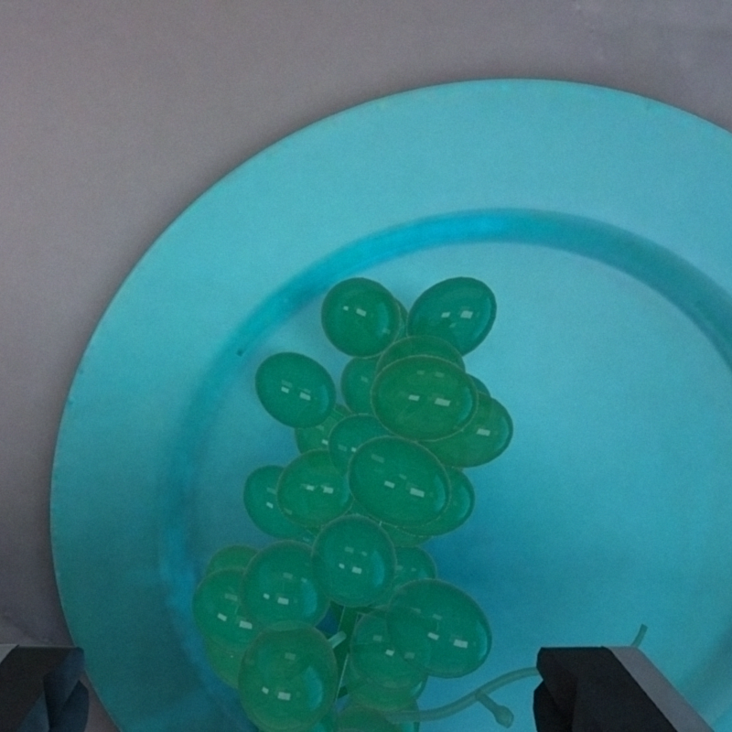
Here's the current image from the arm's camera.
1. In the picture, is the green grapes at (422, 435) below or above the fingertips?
above
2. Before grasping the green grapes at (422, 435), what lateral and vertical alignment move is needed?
0.020 m to the right, then 0.038 m up
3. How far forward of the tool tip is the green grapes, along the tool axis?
0.012 m
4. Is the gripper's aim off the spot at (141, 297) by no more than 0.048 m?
no
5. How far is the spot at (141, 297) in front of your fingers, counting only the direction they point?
0.052 m
